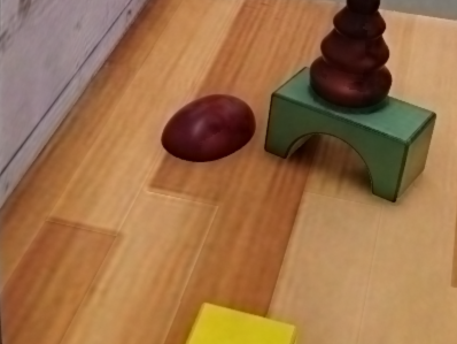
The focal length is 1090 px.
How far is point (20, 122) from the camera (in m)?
0.41
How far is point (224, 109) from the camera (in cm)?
45.4
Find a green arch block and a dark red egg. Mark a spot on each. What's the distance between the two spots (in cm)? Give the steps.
Green arch block: pixel (390, 167), depth: about 42.3 cm
Dark red egg: pixel (218, 137), depth: about 44.6 cm
Difference across the image: about 6.7 cm
Depth difference = 44.6 - 42.3 = 2.3 cm
Total distance = sqrt(difference across the image^2 + depth difference^2) = sqrt(6.7^2 + 2.3^2) = 7.1 cm
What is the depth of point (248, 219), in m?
0.41
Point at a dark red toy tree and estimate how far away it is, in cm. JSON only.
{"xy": [355, 43], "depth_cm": 42.3}
